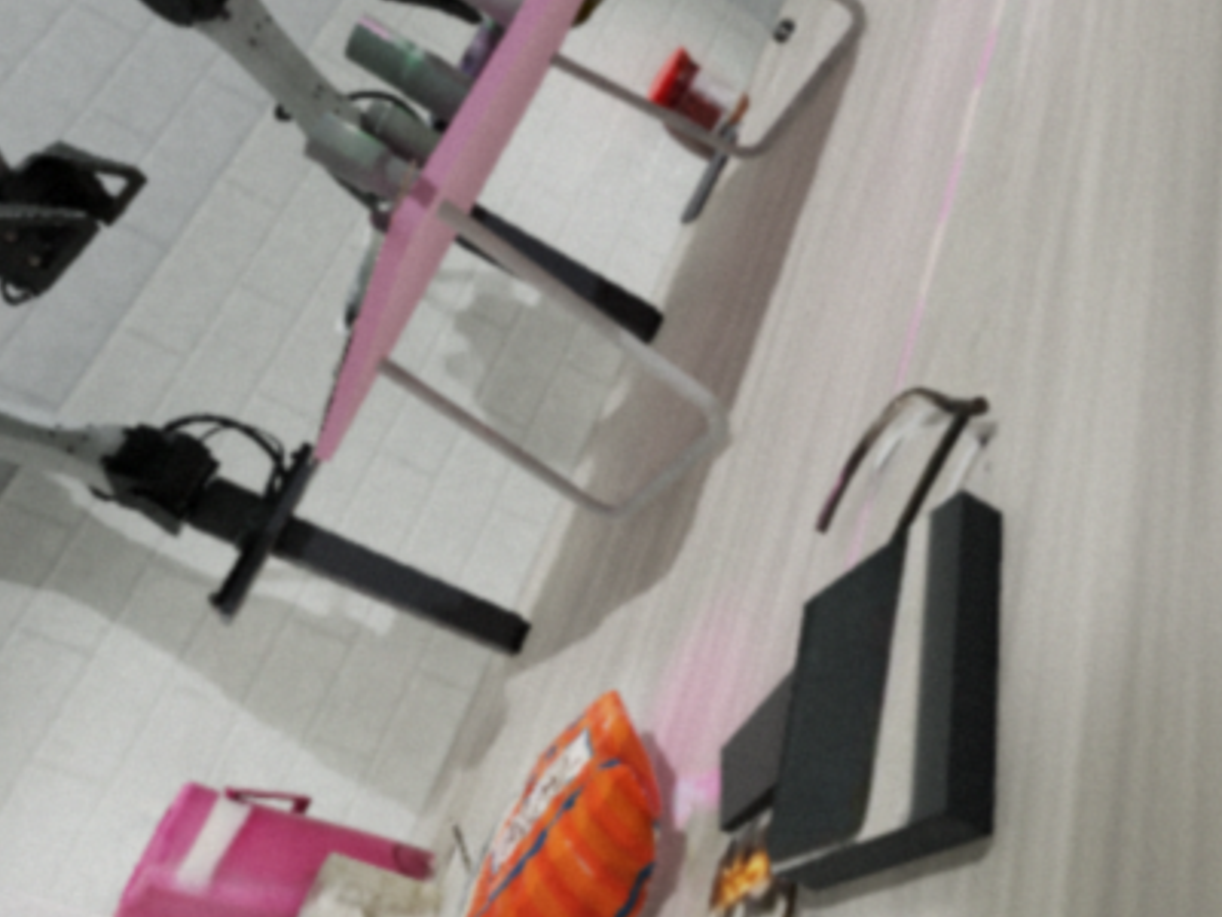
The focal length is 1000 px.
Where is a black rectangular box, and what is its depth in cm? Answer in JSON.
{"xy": [911, 652], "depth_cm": 37.8}
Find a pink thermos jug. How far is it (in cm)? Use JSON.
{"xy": [233, 903], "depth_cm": 91.5}
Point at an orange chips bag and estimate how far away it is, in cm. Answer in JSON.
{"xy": [585, 894], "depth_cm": 50.0}
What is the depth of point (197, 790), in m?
0.957
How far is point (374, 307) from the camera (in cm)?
71.1
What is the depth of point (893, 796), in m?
0.346
